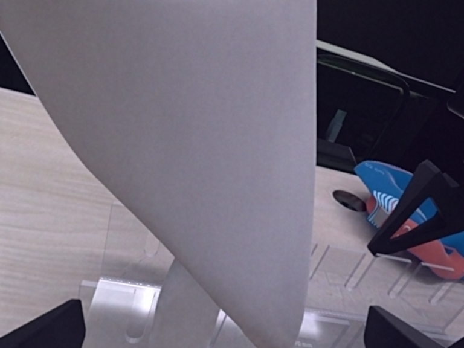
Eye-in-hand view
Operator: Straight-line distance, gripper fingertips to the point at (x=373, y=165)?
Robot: 41.4 cm.
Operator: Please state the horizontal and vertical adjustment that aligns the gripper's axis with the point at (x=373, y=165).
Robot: In gripper coordinates, pointing the fingers straight at the point at (x=373, y=165) calls for a shift of 18.9 cm right and 7.5 cm down.
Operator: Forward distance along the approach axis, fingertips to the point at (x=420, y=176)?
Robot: About 15.2 cm along the axis.
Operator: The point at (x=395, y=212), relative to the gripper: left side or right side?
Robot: Right for the point at (x=395, y=212).
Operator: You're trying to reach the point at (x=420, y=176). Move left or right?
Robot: Easy: right.
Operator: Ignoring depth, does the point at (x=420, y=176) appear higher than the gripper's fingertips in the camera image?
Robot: Yes.
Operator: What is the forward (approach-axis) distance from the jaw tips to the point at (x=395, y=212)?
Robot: Roughly 14.9 cm ahead of the tips.
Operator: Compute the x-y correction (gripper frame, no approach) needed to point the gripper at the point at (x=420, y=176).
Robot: To center the point at (x=420, y=176) on the tool axis, the gripper moves 13.8 cm right and 1.0 cm down.
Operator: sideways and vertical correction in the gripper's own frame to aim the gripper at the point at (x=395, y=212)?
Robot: Move the gripper 12.3 cm right and 3.8 cm down.
